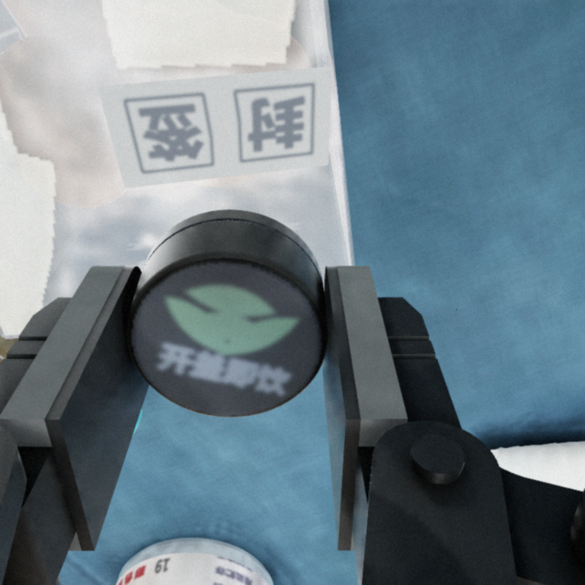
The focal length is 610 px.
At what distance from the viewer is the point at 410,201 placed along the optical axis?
0.242 m

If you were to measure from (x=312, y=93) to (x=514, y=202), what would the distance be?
0.518ft

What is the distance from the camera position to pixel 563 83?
0.219 m

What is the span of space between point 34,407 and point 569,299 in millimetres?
250

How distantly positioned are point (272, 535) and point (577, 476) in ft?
0.545

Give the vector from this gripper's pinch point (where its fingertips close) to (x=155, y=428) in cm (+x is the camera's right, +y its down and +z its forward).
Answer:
(-5.9, 6.1, 20.8)

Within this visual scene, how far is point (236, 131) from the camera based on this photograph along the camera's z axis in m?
0.113

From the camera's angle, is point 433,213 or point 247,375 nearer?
point 247,375

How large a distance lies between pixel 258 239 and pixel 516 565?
5.2 cm

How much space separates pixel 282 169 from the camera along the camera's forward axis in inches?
4.60

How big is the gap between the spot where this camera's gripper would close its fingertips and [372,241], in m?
0.163

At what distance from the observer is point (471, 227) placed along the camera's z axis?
24.8cm

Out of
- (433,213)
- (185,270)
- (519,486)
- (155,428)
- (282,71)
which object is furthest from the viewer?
(155,428)

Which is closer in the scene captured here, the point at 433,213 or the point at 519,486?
the point at 519,486

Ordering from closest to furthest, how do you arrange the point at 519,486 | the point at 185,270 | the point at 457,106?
the point at 519,486 → the point at 185,270 → the point at 457,106

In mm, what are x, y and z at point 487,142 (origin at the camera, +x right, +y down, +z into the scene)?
(74, -57, 230)

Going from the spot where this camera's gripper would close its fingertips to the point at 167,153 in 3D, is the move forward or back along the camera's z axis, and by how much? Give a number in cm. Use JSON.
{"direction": "forward", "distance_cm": 1.9}

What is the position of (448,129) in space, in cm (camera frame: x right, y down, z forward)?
(5.8, -6.1, 22.7)

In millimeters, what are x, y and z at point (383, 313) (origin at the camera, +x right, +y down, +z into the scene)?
(13, 3, 89)

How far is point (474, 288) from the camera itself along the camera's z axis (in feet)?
0.863

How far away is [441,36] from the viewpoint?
0.691 feet

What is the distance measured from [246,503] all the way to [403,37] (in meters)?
0.246

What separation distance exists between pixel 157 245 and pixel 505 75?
17.2 centimetres

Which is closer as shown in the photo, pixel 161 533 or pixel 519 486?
pixel 519 486

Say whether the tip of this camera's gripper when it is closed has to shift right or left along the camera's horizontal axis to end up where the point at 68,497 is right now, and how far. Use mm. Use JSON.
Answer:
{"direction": "left", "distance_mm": 17}

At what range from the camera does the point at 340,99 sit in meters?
0.221

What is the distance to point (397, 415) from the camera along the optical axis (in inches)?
2.56
